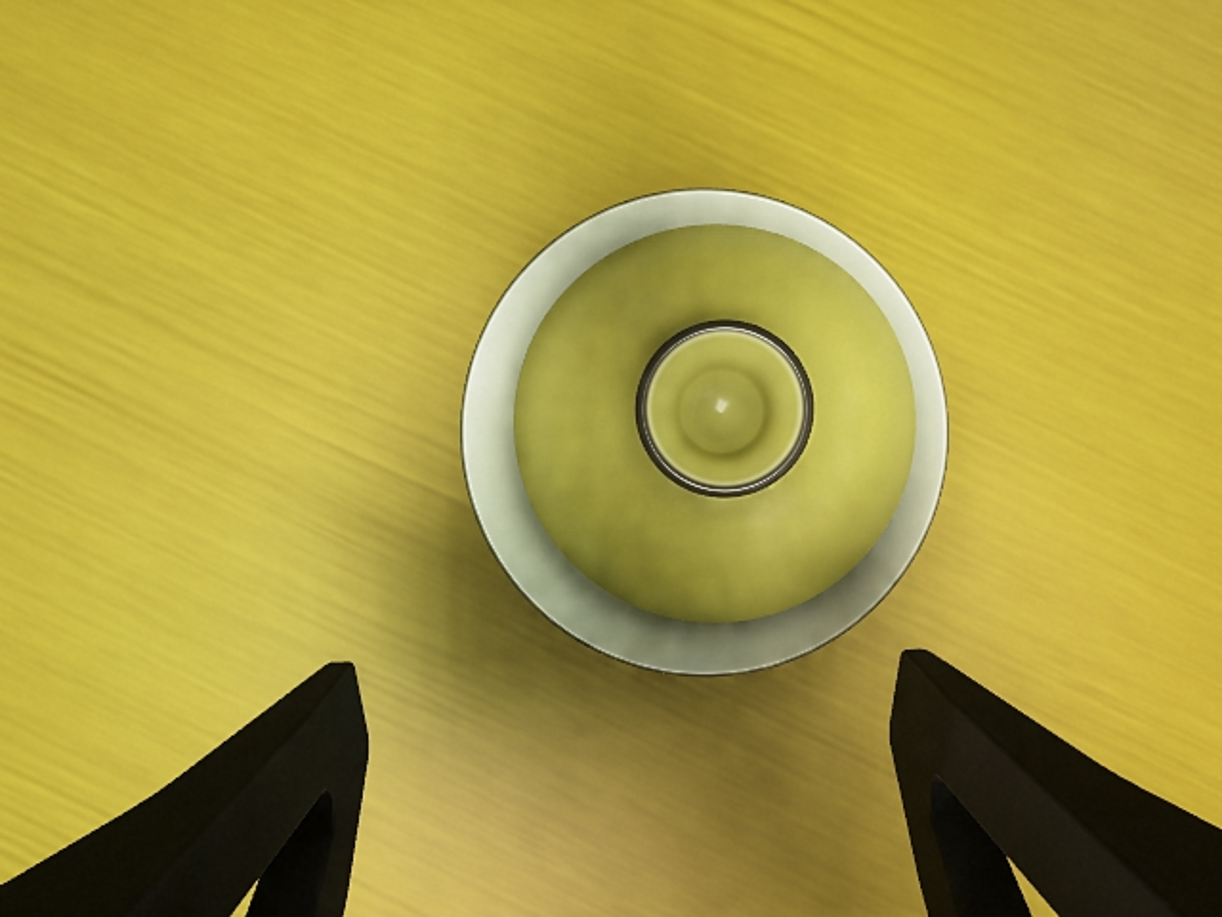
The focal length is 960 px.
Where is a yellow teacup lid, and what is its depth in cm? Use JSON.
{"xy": [785, 440], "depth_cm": 15.1}
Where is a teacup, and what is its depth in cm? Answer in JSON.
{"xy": [718, 648], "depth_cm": 17.9}
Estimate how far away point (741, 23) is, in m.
0.241
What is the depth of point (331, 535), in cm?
23.8
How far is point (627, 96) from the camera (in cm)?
24.1
